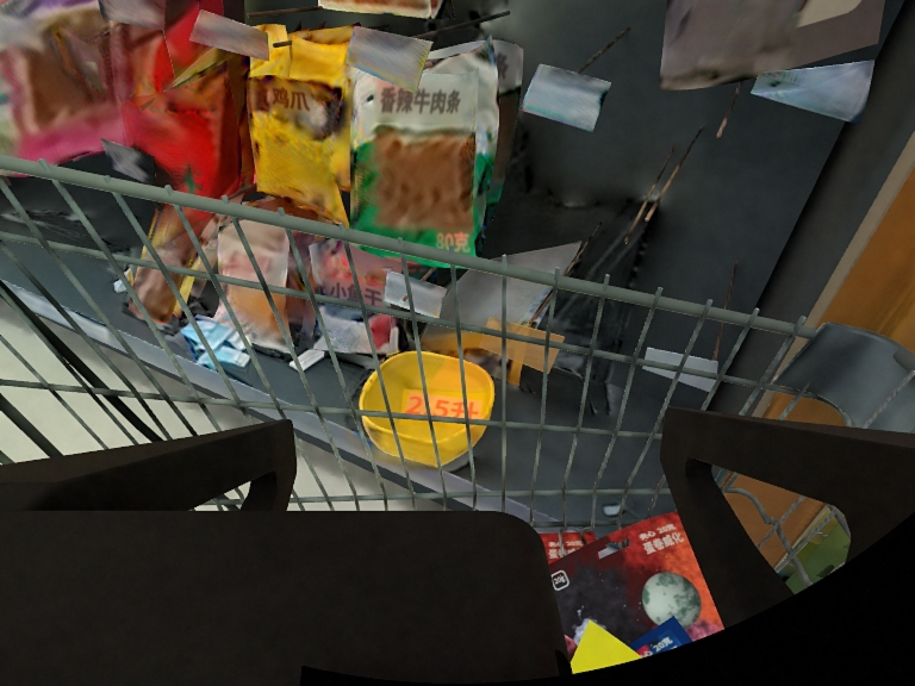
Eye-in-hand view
closer to the fingers: the spot at x=783, y=390 or the spot at x=564, y=546
A. the spot at x=564, y=546
B. the spot at x=783, y=390
B
What's the forward offset of the grey wire shopping cart at x=866, y=393 from the fingertips along the tool axis?
A. 0.401 meters
B. 1.264 meters
C. 0.226 meters
D. 0.712 meters
C
How far left or right of the fingertips is the grey wire shopping cart at x=866, y=393?
A. 0.270 meters to the left
B. 0.270 meters to the right
B
If I want the jaws centered on the spot at x=845, y=528 vertically in the wrist view, how far up or down do I go?
A. 0.178 meters up
B. 0.178 meters down
B
